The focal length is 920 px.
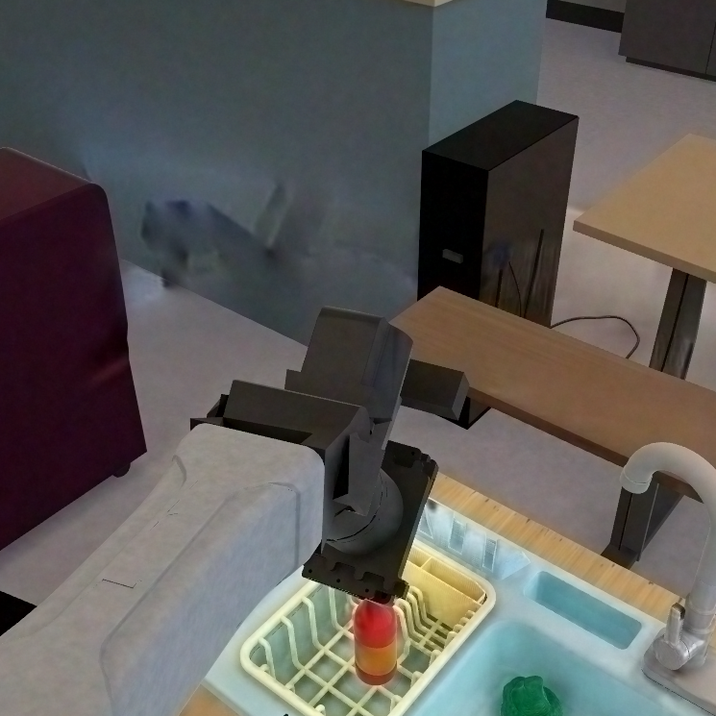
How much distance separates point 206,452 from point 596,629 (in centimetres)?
49.3

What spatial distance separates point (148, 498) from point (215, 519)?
0.032 meters

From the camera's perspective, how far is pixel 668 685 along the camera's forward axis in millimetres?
677

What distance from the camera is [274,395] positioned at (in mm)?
447

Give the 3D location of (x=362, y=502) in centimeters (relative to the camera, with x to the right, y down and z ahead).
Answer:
(0.2, 7.1, 45.5)

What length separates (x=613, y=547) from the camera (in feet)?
6.127

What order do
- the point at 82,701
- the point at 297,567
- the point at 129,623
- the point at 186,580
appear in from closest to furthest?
the point at 82,701 < the point at 129,623 < the point at 186,580 < the point at 297,567

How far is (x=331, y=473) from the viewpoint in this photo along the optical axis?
423 mm

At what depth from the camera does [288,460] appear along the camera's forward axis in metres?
0.392

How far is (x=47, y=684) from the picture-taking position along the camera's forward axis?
0.276m

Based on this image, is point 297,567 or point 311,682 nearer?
point 297,567

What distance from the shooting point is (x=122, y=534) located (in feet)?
1.131

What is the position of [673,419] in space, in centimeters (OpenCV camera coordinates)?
(32.4, 6.4, 93.9)

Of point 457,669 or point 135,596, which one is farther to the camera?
point 457,669

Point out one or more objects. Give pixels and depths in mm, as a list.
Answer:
- green broccoli (540, 713): 698 mm
- yellow dish rack (430, 586): 768 mm
- red sauce bottle (379, 658): 686 mm
- grey faucet spout (678, 636): 656 mm

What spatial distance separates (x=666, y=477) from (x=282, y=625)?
394 mm

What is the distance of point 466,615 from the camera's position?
73.6 cm

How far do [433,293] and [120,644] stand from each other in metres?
0.881
